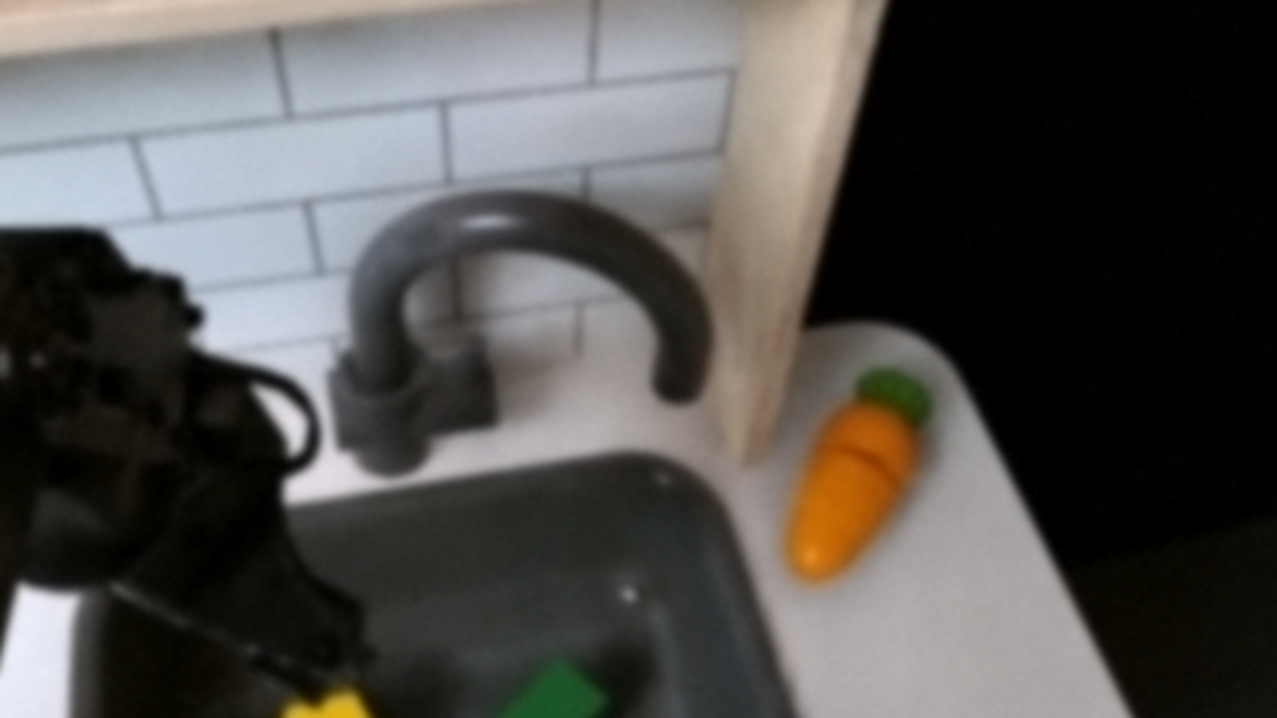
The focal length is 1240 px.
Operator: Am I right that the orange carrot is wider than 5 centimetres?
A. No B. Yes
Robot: A. No
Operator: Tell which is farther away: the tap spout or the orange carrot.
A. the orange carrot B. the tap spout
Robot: A. the orange carrot
